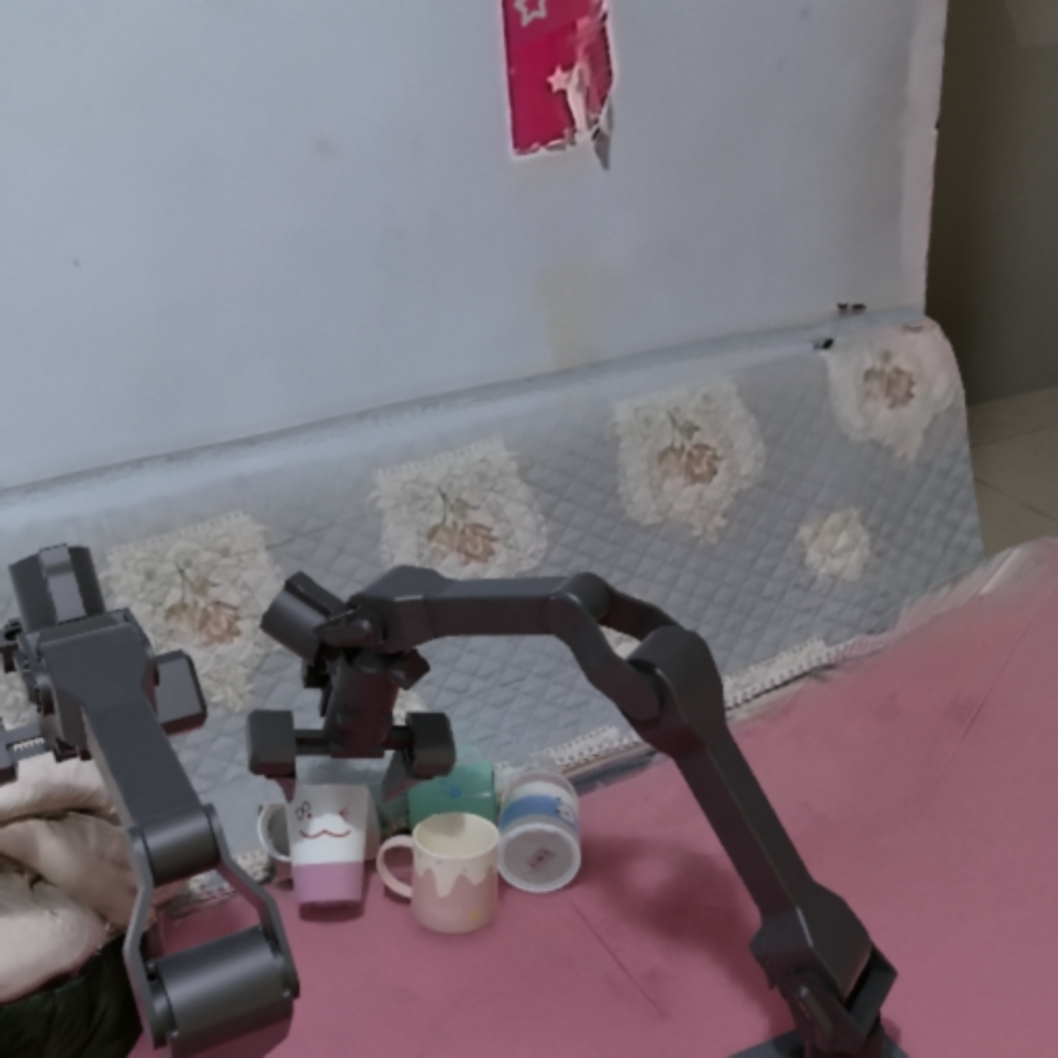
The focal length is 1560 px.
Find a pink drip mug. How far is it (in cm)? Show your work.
Pixel: (443, 893)
Opposite edges: (378, 871), (497, 875)
Size in pixels = √((497 − 378)² + (875 − 871)²) = 119 px
Actual size ≈ 11.9 cm
Depth = focal length × actual size ÷ size in pixels = 1560 × 11.9 ÷ 119 = 156.0 cm
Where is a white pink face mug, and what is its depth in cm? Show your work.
Pixel: (321, 819)
Opposite edges: (313, 785), (313, 907)
Size in pixels = 907 − 785 = 122 px
Actual size ≈ 11.3 cm
Depth = focal length × actual size ÷ size in pixels = 1560 × 11.3 ÷ 122 = 144.5 cm
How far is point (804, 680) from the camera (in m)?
1.85
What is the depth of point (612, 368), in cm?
182.0
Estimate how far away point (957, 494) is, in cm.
194.6
